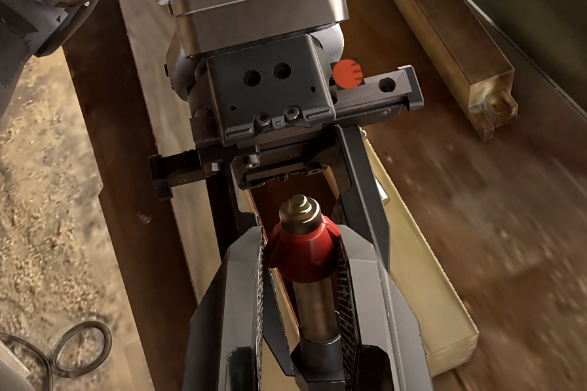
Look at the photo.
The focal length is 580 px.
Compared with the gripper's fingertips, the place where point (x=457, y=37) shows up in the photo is higher.
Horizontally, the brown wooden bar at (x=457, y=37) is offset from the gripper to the right.
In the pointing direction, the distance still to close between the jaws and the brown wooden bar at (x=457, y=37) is 293 mm.
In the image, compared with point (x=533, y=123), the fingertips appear lower.
